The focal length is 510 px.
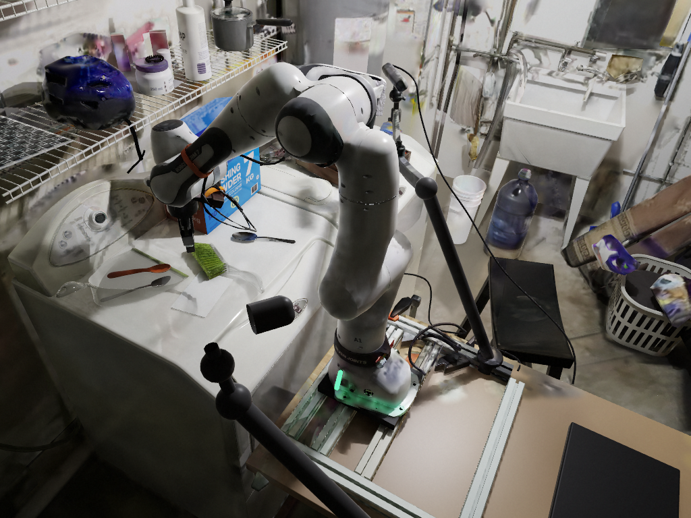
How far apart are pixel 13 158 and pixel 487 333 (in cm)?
207.0

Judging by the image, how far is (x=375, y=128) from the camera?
2117 mm

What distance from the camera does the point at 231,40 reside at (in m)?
1.766

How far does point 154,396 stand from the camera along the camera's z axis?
1313 millimetres

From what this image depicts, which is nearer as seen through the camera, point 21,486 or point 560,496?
point 560,496

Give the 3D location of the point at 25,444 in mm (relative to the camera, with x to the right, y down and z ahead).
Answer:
(-1145, 666, 1819)

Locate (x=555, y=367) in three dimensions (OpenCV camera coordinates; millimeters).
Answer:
(669, 347, 1616)

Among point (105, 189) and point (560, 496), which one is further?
point (105, 189)

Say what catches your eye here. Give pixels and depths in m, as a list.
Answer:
- water jug (505, 217): 2.741 m
- white jar (146, 85): 1.475 m
- green brush (204, 253): 1.399 m
- orange utensil (163, 268): 1.386 m
- blue helmet (76, 85): 1.248 m
- grey pot (230, 32): 1.750 m

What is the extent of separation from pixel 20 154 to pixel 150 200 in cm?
43.2

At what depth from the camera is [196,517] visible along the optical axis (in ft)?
5.758

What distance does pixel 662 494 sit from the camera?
109.8cm

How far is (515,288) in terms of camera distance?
1776 mm

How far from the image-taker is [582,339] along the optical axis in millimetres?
2499

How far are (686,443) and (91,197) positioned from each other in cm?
163.6

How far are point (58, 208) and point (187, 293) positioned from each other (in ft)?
1.324

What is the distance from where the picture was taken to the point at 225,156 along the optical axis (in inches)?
38.12

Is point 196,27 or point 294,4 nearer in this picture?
point 196,27
